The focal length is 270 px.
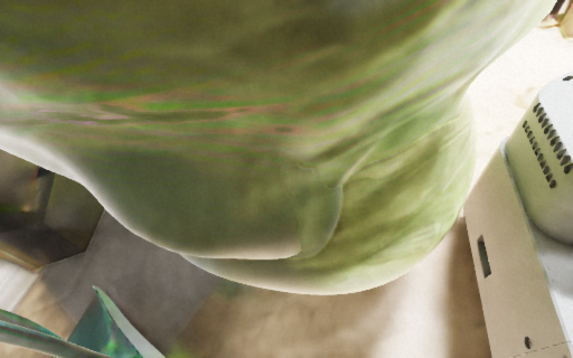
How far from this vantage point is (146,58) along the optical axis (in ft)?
0.352

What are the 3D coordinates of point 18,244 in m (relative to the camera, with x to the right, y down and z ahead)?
(-0.661, 0.162, 0.671)

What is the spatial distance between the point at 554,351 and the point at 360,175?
0.304 meters

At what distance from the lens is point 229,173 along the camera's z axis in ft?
0.641

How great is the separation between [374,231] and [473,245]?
360mm

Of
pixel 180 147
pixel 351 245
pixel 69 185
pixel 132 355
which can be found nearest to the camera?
pixel 180 147

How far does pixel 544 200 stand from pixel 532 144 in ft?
0.294

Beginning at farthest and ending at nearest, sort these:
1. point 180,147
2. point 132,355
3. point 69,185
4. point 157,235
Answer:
point 69,185 > point 132,355 > point 157,235 > point 180,147

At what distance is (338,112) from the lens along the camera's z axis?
0.478 ft

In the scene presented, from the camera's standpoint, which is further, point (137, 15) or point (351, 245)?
point (351, 245)

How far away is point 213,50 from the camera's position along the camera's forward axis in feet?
0.359

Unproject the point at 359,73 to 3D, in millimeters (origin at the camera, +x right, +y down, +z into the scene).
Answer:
(34, -49, 126)

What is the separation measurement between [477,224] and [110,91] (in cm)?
63.3

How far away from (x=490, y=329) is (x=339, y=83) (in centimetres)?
54.3

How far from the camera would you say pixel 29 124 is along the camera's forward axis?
157mm

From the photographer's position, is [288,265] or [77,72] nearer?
[77,72]

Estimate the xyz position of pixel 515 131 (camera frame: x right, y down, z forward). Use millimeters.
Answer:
(379, -79, 450)

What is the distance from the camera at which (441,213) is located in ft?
1.161

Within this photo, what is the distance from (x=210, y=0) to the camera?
0.325ft

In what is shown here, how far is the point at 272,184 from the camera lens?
218 millimetres

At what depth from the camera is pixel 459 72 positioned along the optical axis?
0.678 feet

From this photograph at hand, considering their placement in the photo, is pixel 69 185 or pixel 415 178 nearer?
pixel 415 178

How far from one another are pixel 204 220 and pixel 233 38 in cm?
14.7
